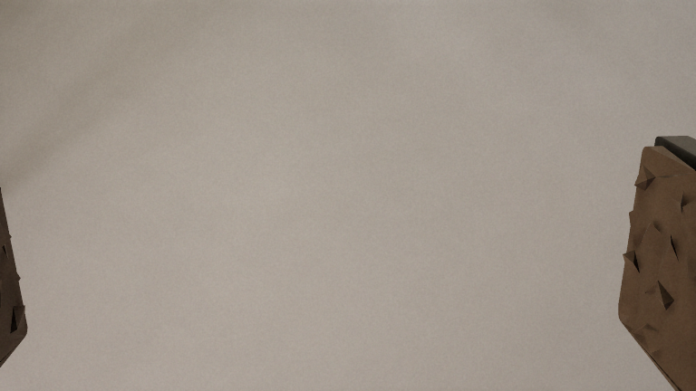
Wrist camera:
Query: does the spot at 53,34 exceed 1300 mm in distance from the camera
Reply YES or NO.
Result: NO
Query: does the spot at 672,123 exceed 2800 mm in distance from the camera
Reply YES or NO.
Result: NO
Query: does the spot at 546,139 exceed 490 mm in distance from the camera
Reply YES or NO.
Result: YES
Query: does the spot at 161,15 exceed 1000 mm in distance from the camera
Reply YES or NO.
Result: NO
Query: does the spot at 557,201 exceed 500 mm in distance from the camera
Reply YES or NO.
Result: YES
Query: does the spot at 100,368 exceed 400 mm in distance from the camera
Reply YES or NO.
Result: YES
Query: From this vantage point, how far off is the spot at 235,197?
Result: ~917 mm
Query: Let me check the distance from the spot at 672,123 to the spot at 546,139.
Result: ~297 mm
